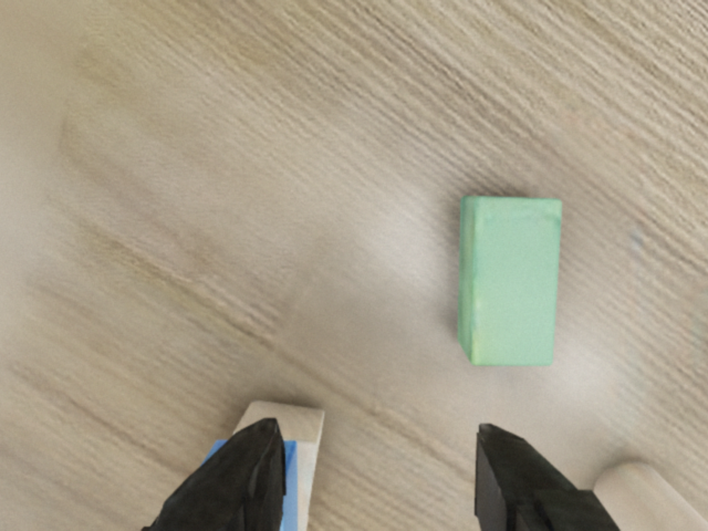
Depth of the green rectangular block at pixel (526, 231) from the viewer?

17.2 centimeters

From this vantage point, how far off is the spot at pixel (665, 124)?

19.4 centimeters

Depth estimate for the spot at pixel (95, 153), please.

20.3 centimeters

